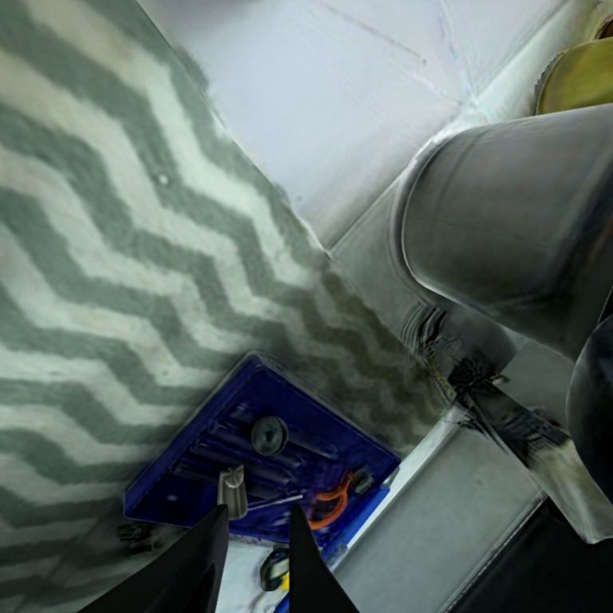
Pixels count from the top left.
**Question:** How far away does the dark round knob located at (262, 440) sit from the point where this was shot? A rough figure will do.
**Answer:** 4in.

